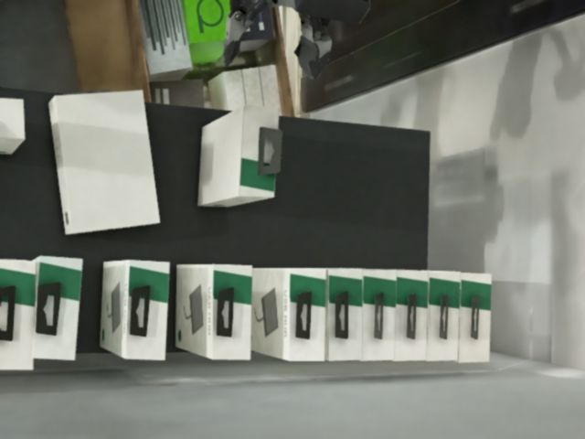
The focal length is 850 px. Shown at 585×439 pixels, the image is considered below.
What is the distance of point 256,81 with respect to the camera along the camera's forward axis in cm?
195.0

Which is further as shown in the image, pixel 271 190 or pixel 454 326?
pixel 454 326

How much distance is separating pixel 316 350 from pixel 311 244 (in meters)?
0.207

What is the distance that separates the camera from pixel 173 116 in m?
1.055

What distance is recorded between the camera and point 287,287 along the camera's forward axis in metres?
0.942

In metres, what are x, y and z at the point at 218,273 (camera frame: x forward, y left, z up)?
(0.906, 0.079, -0.057)

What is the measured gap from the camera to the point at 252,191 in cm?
92.3

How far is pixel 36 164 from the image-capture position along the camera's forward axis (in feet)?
3.254

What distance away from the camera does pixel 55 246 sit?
39.21 inches

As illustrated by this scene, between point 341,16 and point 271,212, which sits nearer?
point 341,16

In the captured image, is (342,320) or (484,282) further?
(484,282)

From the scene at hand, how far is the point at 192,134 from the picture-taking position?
1063mm

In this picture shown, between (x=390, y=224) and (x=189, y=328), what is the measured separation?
0.331 meters

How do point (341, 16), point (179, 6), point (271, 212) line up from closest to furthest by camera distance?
point (341, 16) < point (271, 212) < point (179, 6)

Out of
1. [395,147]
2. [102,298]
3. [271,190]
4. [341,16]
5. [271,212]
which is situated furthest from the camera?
[395,147]

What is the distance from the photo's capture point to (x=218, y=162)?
0.992 meters

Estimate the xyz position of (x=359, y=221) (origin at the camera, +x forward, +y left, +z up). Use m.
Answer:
(1.144, -0.090, -0.003)

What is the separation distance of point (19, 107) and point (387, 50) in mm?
909

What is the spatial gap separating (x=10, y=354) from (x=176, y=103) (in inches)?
44.41

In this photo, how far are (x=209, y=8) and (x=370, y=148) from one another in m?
0.848

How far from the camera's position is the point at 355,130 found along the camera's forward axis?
3.763 feet

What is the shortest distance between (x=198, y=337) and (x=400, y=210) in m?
0.365

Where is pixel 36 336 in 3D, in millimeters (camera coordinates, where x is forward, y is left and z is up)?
(833, 251, -114)
